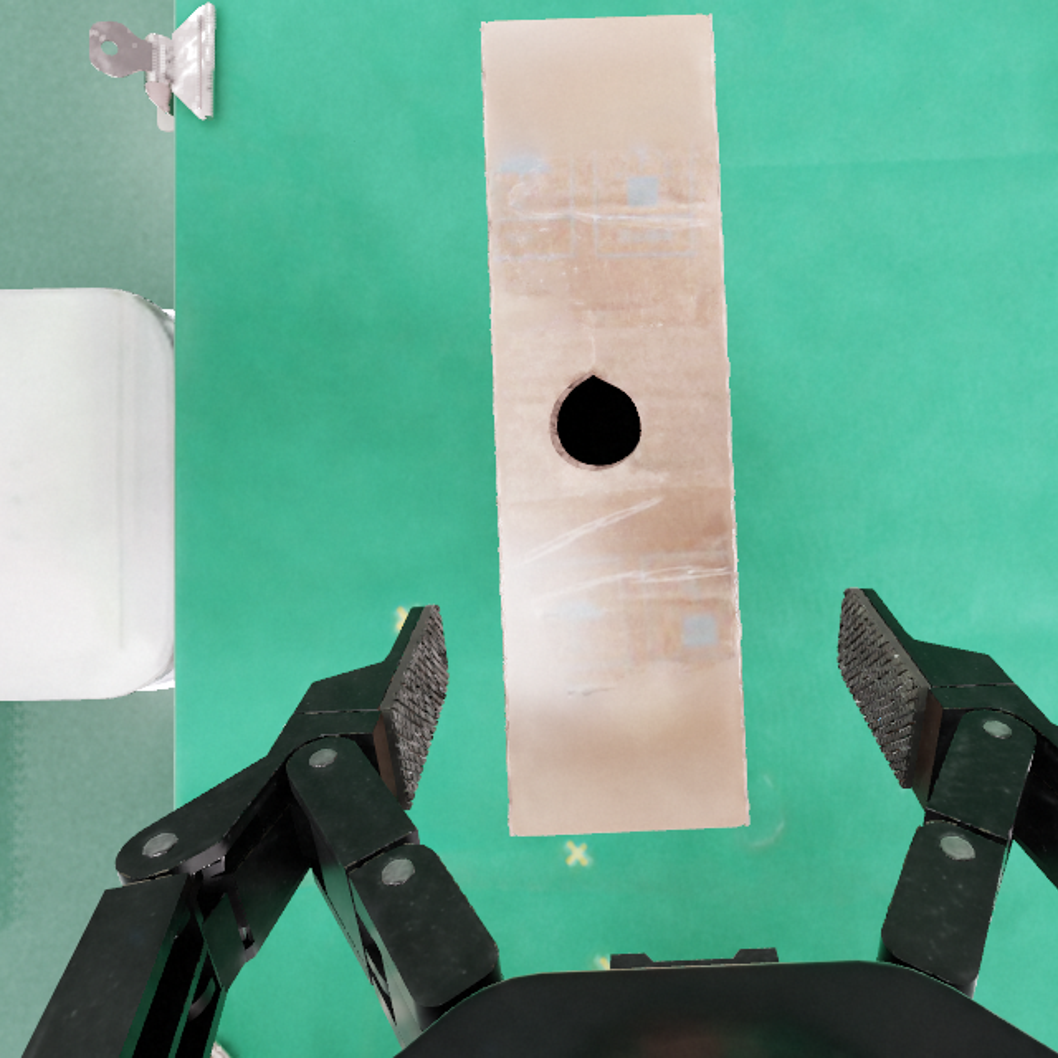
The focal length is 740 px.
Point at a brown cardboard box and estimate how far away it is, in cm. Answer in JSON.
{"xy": [576, 395], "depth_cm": 20.1}
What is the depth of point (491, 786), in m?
0.398
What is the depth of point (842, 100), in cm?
41.2
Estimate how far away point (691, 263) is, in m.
0.162
